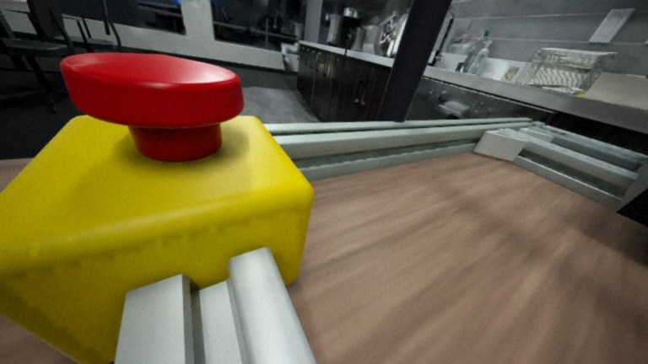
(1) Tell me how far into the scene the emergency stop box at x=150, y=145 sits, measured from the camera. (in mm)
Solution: About 56 mm from the camera.
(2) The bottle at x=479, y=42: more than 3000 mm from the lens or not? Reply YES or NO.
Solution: NO
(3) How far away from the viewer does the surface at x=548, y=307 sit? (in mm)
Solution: Roughly 106 mm.
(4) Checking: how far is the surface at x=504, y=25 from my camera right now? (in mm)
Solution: It's roughly 1200 mm from the lens.
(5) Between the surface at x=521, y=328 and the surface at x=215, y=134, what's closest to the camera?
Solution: The nearer one is the surface at x=215, y=134.
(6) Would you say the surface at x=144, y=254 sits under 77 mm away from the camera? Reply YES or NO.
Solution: YES
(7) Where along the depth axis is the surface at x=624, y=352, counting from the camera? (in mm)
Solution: 94 mm, roughly.
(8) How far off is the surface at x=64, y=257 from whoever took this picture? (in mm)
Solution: Roughly 38 mm from the viewpoint.
